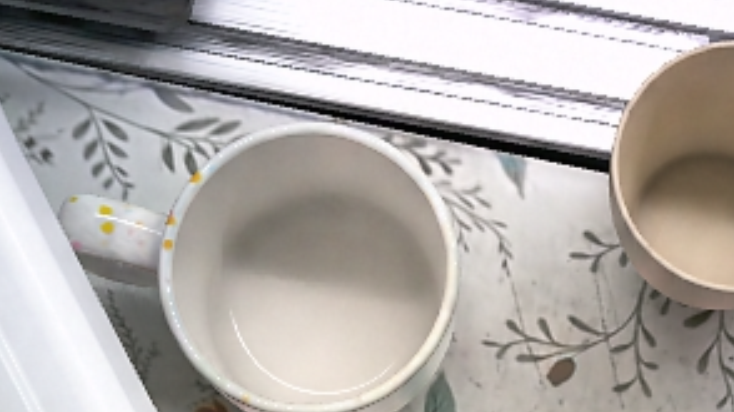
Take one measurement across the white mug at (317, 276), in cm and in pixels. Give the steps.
True span ~ 9.0 cm
Opposite edges: (170, 327), (454, 229)
Span in the image = sqrt((454 - 170)**2 + (327 - 229)**2) = 300 px
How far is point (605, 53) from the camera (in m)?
0.862
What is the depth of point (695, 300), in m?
0.781
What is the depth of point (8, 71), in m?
0.849
